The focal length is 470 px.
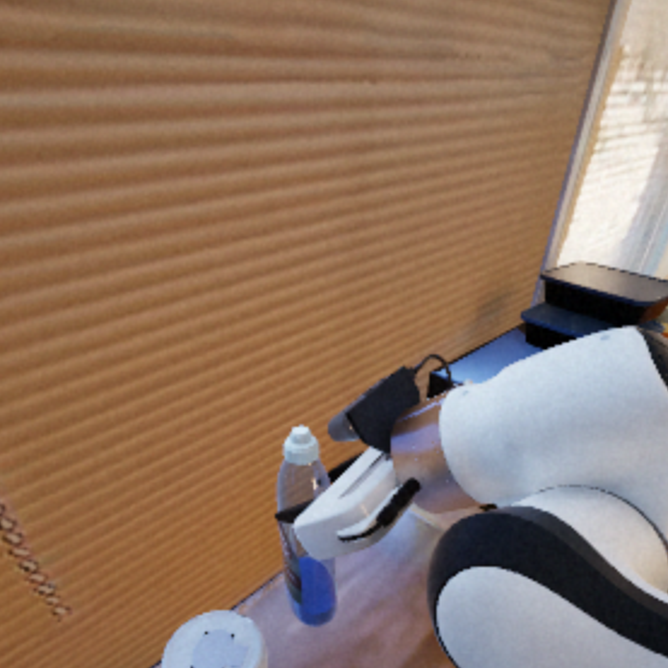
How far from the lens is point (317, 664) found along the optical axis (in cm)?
55.6

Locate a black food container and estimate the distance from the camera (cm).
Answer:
(620, 288), 94.0 cm

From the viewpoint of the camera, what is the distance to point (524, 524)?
194 millimetres

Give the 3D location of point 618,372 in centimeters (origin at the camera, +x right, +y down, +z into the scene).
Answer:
(14.3, 2.8, 24.1)

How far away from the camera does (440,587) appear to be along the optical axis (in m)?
0.199

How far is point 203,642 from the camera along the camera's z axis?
40.3cm

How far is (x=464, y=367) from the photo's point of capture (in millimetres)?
897

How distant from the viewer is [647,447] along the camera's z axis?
231mm

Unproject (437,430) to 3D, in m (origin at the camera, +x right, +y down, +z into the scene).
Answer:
(0.069, 0.074, 0.308)

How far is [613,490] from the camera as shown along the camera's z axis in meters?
0.249

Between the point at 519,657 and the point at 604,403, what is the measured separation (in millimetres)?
135

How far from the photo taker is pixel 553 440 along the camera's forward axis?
0.829 ft
